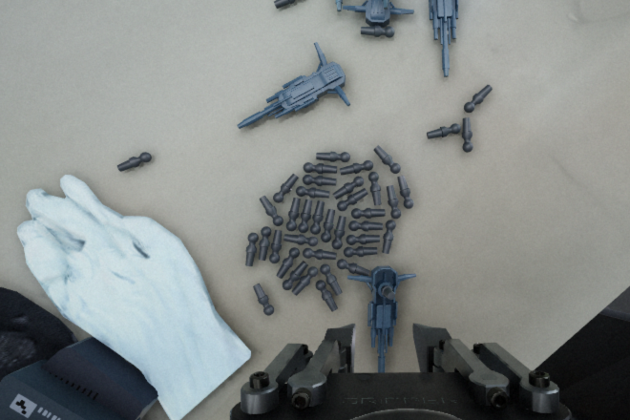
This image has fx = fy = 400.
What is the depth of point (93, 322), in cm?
27.0
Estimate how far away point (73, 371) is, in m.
0.253
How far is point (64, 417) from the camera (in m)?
0.236
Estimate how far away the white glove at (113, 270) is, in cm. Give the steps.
Physical size ~ 18.3 cm
Opposite edges: (30, 190), (226, 378)
Size in pixels = sqrt((226 - 30)**2 + (378 - 190)**2) = 272 px
Distance from the camera = focal length * physical size / size in pixels = 400 * 18.3 / 272 = 26.9 cm
